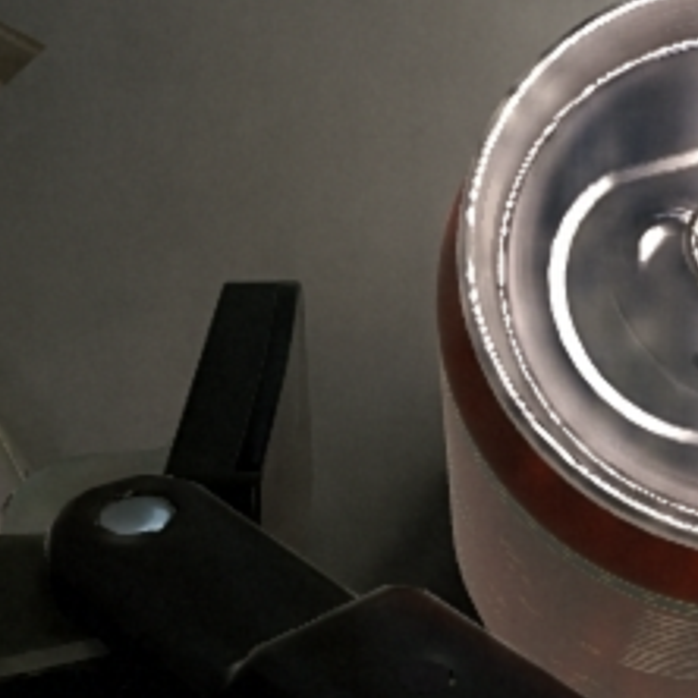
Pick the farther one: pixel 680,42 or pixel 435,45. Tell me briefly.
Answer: When pixel 680,42 and pixel 435,45 are compared by camera distance, the farther is pixel 435,45.
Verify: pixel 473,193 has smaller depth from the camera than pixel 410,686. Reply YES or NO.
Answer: NO
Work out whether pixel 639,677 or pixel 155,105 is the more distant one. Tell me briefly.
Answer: Looking at pixel 639,677 and pixel 155,105, the one further back is pixel 155,105.
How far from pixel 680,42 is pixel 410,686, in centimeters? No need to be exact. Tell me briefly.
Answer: The segment joining pixel 410,686 and pixel 680,42 has a length of 9 centimeters.
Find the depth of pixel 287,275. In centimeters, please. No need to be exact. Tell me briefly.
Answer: The depth of pixel 287,275 is 26 centimeters.
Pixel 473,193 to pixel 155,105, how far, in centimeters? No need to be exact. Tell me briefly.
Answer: Pixel 473,193 and pixel 155,105 sit about 13 centimeters from each other.
